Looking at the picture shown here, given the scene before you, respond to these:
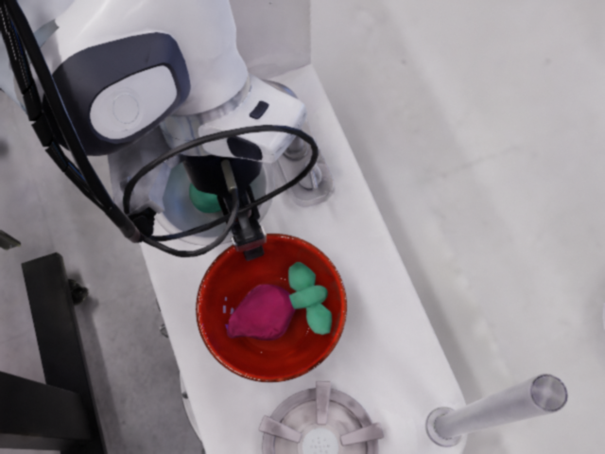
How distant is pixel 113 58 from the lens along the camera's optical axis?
453 mm

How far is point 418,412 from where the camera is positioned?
2.519 feet

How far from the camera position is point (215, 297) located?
72.6cm

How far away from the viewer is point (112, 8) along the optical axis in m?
0.456

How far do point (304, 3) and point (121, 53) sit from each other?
399mm

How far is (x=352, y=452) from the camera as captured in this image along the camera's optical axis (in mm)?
745

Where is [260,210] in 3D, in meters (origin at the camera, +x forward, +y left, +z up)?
(0.852, 0.054, 0.021)

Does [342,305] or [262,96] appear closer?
[262,96]

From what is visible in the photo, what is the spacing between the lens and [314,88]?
35.95 inches

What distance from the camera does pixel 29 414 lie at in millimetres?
874

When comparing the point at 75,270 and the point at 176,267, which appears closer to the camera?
the point at 176,267

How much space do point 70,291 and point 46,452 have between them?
0.932 feet

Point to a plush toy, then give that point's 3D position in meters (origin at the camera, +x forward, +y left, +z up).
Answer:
(264, 313), at (0.699, 0.040, -0.091)

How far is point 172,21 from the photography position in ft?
1.562

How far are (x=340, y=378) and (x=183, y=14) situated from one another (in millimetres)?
469

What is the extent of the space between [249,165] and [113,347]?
2.444 ft

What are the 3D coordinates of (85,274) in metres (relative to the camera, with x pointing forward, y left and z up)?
(1.276, 0.418, -0.092)

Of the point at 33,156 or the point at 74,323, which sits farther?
the point at 33,156
